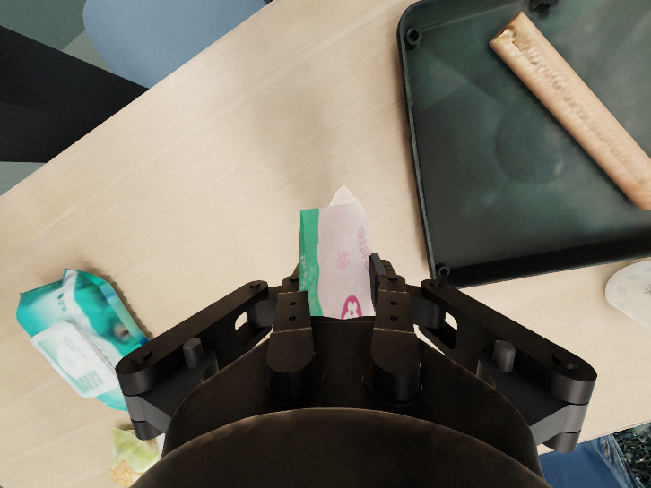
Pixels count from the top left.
How far is the teal wet wipes pack seen at (x=58, y=314) displaced vertically from the end effector's aim, in the end effector frame, in cm? A rough figure will do.

10 cm down

How far is the wooden rolling pin seen at (x=646, y=184) displaced vertically from the end effector's aim, in the end effector frame, in cm? A rough figure will do.

5 cm up

The gripper needs to line up with the wooden rolling pin seen at (x=646, y=184); what side-to-side move does that take, in cm? A rough figure will do.

30 cm right

How far apart sideways are the gripper tips and the teal wet wipes pack seen at (x=58, y=314), and in what direction, in cm? A rough figure will do.

33 cm left

Given the gripper's current pointing direction, how far ahead of the fingertips is the wooden rolling pin seen at (x=646, y=184), in cm? A rough figure will do.

10 cm

